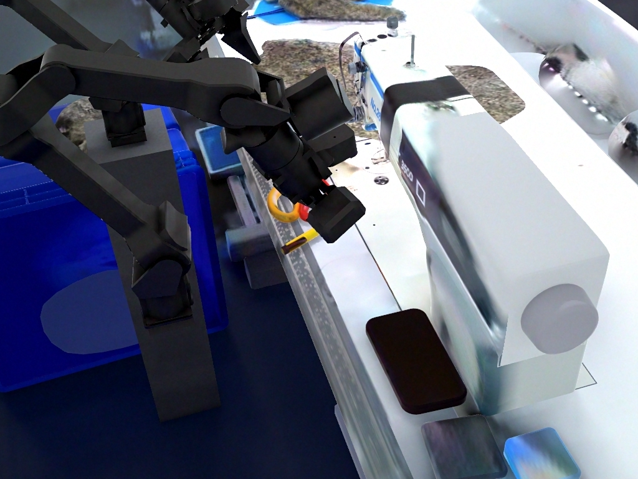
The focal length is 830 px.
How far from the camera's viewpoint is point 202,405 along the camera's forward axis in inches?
74.00

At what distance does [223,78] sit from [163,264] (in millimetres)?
255

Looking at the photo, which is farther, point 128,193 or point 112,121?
point 112,121

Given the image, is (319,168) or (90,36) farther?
(90,36)

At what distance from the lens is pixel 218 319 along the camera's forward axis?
2.077 metres

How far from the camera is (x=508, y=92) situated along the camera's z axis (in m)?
1.516

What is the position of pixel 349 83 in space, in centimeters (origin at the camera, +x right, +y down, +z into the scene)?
(5.8, -29.2, 156.1)

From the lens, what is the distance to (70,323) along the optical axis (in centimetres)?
200.7

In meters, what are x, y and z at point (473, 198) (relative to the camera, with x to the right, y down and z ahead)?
(0.173, -0.046, 0.934)

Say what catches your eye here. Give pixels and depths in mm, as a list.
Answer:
- blue sheet (280, 19): 1769 mm
- grey knob (572, 315): 846 mm
- black case (425, 390): 1000 mm
- dark case (460, 447): 944 mm

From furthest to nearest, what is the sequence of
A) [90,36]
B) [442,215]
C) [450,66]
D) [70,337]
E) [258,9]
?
[70,337] → [258,9] → [450,66] → [90,36] → [442,215]

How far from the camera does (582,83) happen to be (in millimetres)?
1723

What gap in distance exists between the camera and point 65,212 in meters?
2.159

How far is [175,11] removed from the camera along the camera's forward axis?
1.236m

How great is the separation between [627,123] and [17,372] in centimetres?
145.6

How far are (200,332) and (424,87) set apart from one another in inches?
32.60

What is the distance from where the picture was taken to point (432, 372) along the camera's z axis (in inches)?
40.15

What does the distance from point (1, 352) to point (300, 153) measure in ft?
4.388
